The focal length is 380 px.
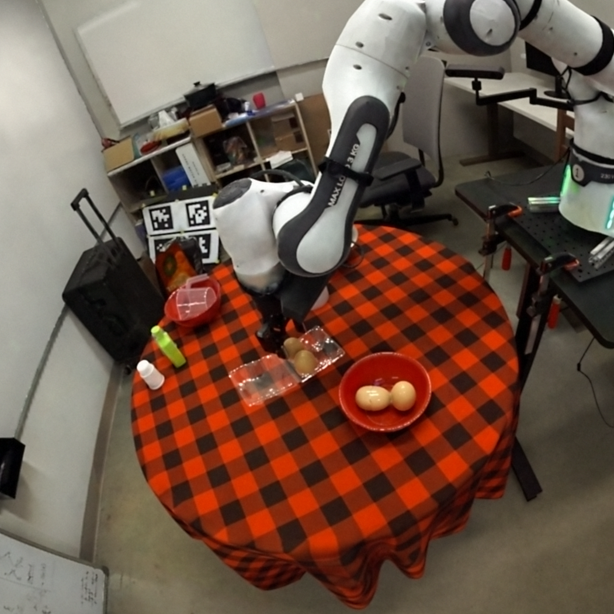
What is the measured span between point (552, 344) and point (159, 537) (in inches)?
74.26

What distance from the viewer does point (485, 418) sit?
0.602 m

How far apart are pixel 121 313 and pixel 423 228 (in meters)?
1.832

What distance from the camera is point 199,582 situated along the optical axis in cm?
109.0

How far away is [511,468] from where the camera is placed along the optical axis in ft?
3.782

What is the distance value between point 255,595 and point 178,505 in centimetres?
75.4

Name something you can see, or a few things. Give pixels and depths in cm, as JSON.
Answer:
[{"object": "clear plastic egg carton", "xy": [260, 385], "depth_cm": 75.7}]

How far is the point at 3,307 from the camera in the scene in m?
1.176

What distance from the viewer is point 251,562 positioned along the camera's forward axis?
2.239 ft

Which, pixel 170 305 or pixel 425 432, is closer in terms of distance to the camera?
pixel 425 432

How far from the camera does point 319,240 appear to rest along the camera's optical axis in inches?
18.87

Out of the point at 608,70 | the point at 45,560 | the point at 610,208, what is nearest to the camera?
the point at 608,70

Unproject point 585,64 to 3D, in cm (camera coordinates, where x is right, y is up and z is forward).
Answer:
(45.2, 39.7, 40.8)

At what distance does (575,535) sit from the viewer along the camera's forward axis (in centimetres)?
89.8

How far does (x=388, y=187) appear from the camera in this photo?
1.790 m

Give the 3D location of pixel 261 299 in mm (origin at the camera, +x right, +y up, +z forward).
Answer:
(-77, 12, 636)

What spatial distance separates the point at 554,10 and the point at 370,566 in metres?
1.001

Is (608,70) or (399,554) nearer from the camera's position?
(608,70)
